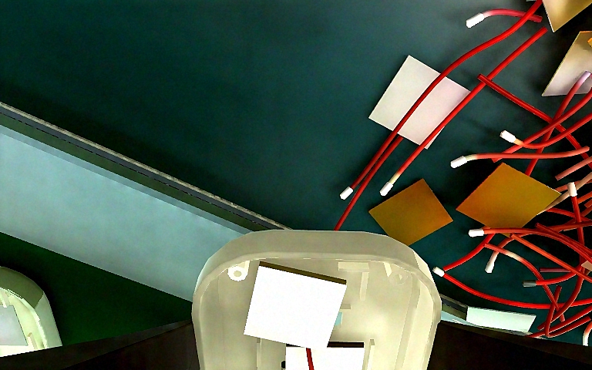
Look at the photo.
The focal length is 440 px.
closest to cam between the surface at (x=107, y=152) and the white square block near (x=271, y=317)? white square block near (x=271, y=317)
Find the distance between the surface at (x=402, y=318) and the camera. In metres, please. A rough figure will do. 0.11
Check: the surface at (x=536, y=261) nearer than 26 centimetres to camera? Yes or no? yes
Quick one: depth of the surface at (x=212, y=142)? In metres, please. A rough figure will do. 0.14
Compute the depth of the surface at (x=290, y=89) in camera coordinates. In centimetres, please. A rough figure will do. 13
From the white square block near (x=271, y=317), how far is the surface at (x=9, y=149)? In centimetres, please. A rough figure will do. 9
